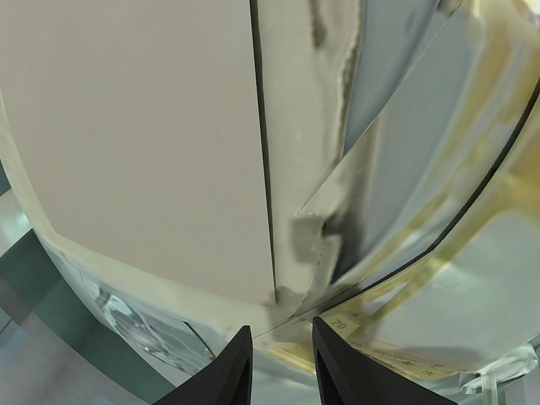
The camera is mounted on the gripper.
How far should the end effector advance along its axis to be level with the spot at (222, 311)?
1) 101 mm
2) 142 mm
2)

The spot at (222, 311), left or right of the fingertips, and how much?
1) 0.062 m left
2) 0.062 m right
1)

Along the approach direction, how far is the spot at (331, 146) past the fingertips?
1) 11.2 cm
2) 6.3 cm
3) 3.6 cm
2)

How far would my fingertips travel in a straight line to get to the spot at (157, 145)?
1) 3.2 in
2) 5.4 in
2)

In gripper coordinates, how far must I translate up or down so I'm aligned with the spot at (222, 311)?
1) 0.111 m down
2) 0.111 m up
1)

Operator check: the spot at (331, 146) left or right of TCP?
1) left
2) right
2)

